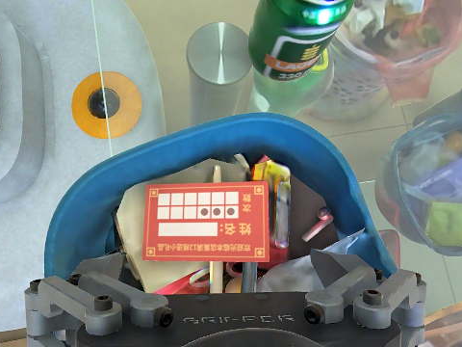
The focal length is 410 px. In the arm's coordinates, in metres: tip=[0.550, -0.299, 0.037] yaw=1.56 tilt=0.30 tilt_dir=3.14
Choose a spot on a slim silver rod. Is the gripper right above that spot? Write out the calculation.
Slim silver rod: at (251, 287)
Where the gripper would land: (210, 250)
Error right in the image ~ 0.026 m
Error up in the image ~ -0.025 m
Image right, in the arm's axes = (cos(yaw), sin(yaw)) = (cos(1.56), sin(1.56)) = (0.011, 1.000)
Image up, in the arm's axes = (-sin(yaw), cos(yaw)) = (-1.000, 0.011)
Move = error right * image right + error up * image up = 0.026 * (0.011, 1.000) + (-0.025) * (-1.000, 0.011) = (0.025, 0.026) m
Goal = tip + move = (0.550, -0.299) + (0.025, 0.026) = (0.575, -0.273) m
Length of the move = sqrt(0.025**2 + 0.026**2) = 0.036 m
Lined up (within 0.02 m)? 0.036 >= 0.02, so no
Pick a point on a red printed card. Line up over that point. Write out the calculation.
Red printed card: at (185, 228)
Where the gripper would land: (210, 250)
Error right in the image ~ -0.017 m
Error up in the image ~ 0.015 m
Image right, in the arm's axes = (cos(yaw), sin(yaw)) = (cos(1.56), sin(1.56)) = (0.011, 1.000)
Image up, in the arm's axes = (-sin(yaw), cos(yaw)) = (-1.000, 0.011)
Move = error right * image right + error up * image up = -0.017 * (0.011, 1.000) + 0.015 * (-1.000, 0.011) = (-0.015, -0.017) m
Goal = tip + move = (0.550, -0.299) + (-0.015, -0.017) = (0.535, -0.316) m
Length of the move = sqrt((-0.015)**2 + (-0.017)**2) = 0.023 m
Already lined up (within 0.02 m)? 0.023 >= 0.02, so no
